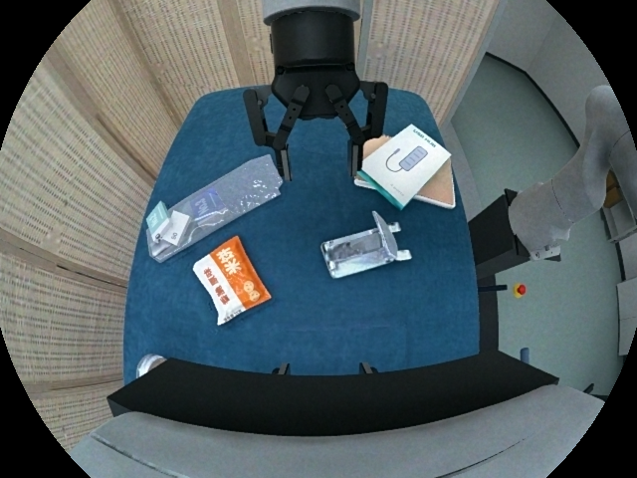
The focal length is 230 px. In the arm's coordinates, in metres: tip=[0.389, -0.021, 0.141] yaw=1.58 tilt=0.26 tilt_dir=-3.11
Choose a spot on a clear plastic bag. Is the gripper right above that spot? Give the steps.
Clear plastic bag: at (263, 181)
Going straight down, the gripper lands at: (322, 350)
Gap right in the picture: about -0.110 m
Gap up in the picture: about 0.292 m
Picture right, in the arm's axes = (cos(yaw), sin(yaw)) = (cos(1.58), sin(1.58)) = (-0.009, 1.000)
Picture up, in the arm's axes = (-sin(yaw), cos(yaw)) = (-1.000, -0.009)
Move = gap right * picture right + gap up * picture up = -0.110 * (-0.009, 1.000) + 0.292 * (-1.000, -0.009) = (-0.291, -0.113) m
Target = tip + move = (0.389, -0.021) + (-0.291, -0.113) = (0.098, -0.134) m
Distance to move = sqrt((-0.291)^2 + (-0.113)^2) = 0.312 m
Lined up (within 0.02 m)? 0.312 >= 0.02, so no
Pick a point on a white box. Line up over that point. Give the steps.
White box: at (420, 163)
Going straight down, the gripper lands at: (322, 350)
Gap right in the picture: about 0.194 m
Gap up in the picture: about 0.326 m
Picture right, in the arm's axes = (cos(yaw), sin(yaw)) = (cos(1.58), sin(1.58)) = (-0.009, 1.000)
Picture up, in the arm's axes = (-sin(yaw), cos(yaw)) = (-1.000, -0.009)
Move = gap right * picture right + gap up * picture up = 0.194 * (-0.009, 1.000) + 0.326 * (-1.000, -0.009) = (-0.328, 0.191) m
Target = tip + move = (0.389, -0.021) + (-0.328, 0.191) = (0.061, 0.170) m
Distance to move = sqrt((-0.328)^2 + 0.191^2) = 0.380 m
Lined up already (within 0.02 m)? 0.380 >= 0.02, so no
